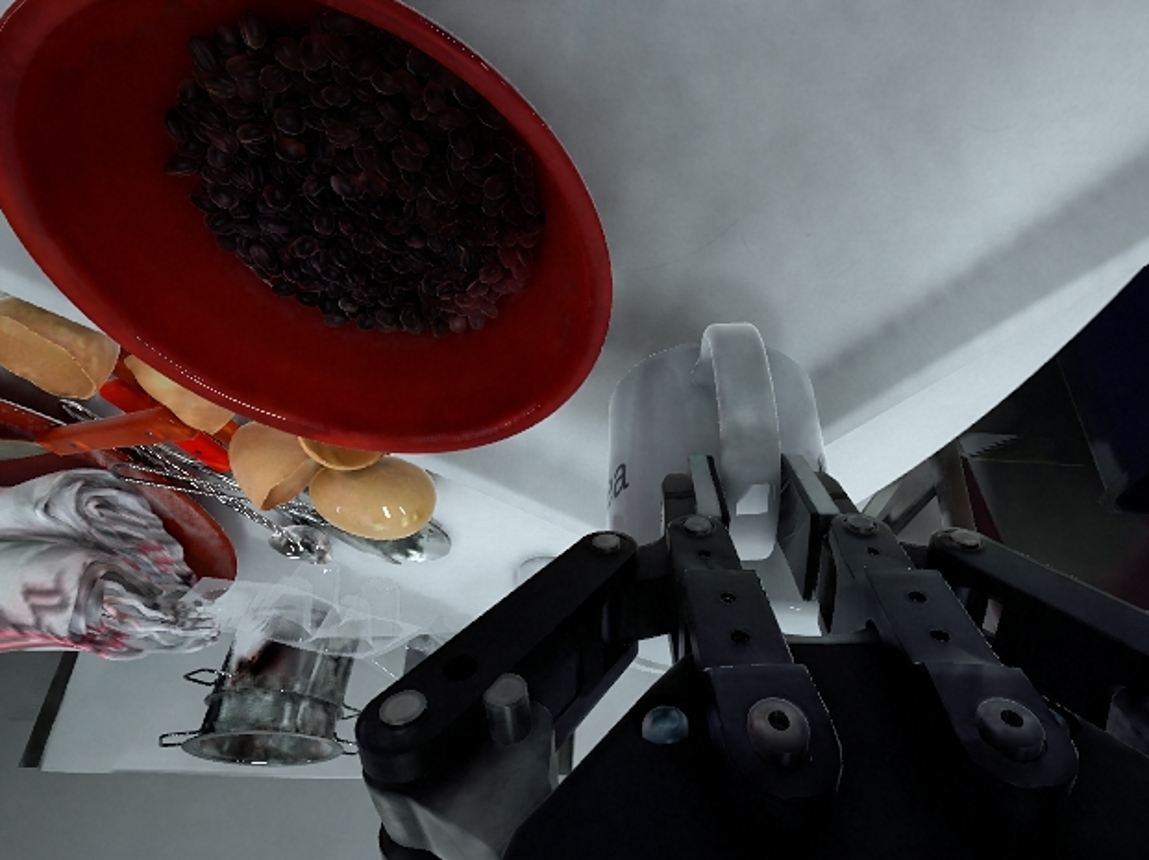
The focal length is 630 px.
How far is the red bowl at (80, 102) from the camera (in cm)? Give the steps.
Real size ≈ 16.0 cm
Edges: (11, 227), (603, 227)
Apparent size = 603 − 11 = 592 px
Depth = focal length × real size / apparent size = 630 × 16.0 / 592 = 17.0 cm
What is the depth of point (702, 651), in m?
0.085
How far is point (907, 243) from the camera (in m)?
0.243
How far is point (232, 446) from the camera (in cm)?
30.4
